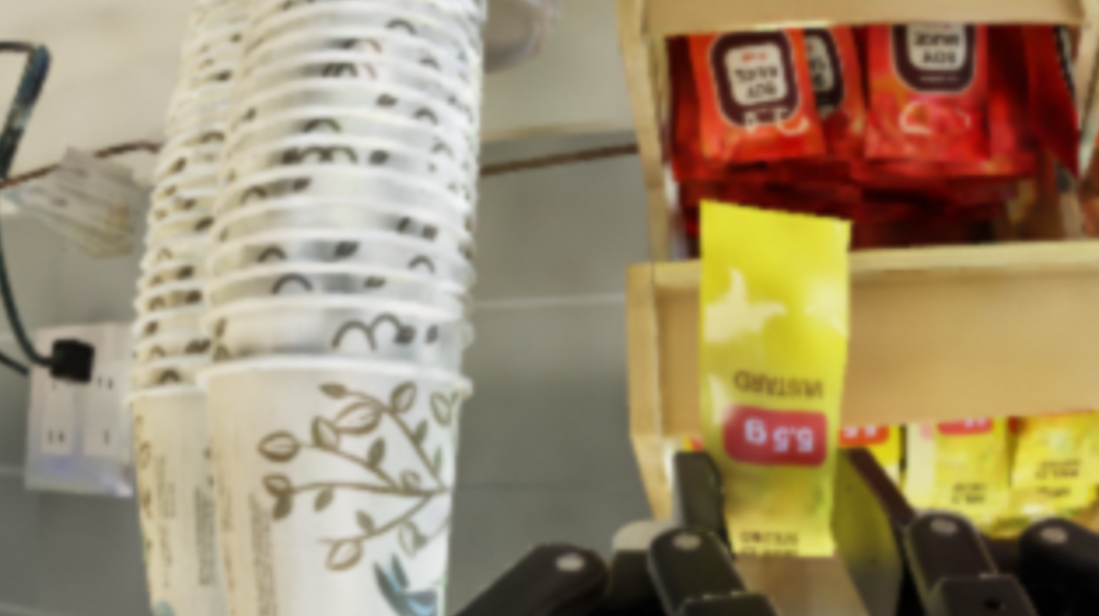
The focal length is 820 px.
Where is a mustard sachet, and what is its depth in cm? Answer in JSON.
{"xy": [771, 285], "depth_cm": 15.7}
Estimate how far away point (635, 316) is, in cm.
22.8
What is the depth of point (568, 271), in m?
0.471
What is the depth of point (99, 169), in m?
0.469
